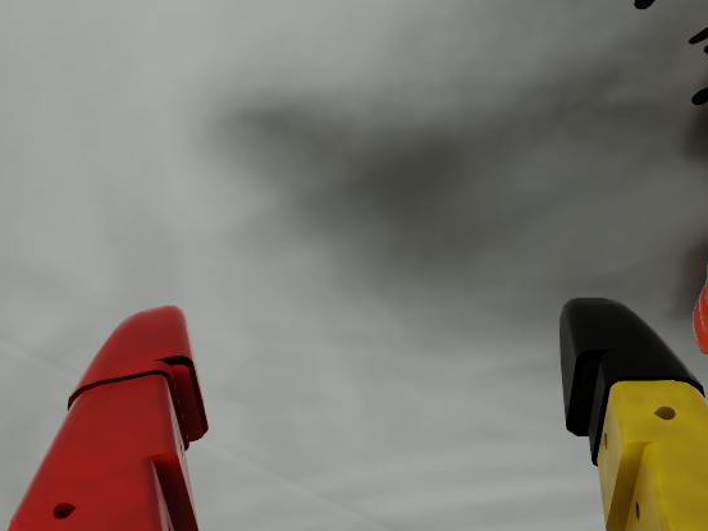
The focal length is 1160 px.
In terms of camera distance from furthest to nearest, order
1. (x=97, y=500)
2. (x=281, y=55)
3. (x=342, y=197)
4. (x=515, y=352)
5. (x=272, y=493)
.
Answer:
(x=272, y=493) → (x=515, y=352) → (x=342, y=197) → (x=281, y=55) → (x=97, y=500)

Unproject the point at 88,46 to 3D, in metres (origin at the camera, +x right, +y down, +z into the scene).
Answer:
(-0.032, -0.026, 0.140)

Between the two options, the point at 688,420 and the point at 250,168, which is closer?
the point at 688,420

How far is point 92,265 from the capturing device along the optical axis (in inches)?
7.26

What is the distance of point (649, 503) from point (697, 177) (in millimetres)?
67

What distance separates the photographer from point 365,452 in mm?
235

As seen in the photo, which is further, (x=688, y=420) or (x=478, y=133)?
(x=478, y=133)

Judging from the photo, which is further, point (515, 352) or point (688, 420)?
point (515, 352)

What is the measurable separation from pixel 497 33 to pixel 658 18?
18mm

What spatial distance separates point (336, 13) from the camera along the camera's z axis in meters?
0.130

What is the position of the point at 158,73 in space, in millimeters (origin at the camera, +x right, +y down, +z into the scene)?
(-24, -24, 143)

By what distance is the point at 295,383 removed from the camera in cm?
21.2

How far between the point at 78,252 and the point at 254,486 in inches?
3.72

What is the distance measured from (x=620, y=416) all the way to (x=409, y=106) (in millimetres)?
59

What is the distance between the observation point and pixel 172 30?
13.6cm

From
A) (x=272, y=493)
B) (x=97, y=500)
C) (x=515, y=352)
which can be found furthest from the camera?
(x=272, y=493)

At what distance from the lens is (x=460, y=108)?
14.2cm

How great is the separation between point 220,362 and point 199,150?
0.062 meters

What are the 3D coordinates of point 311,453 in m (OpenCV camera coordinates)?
(-0.009, 0.038, 0.239)

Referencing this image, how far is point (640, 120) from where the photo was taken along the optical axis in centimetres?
14.0

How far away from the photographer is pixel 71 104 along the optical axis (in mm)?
150

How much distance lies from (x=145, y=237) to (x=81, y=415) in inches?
3.16

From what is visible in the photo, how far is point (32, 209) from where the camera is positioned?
0.172 meters
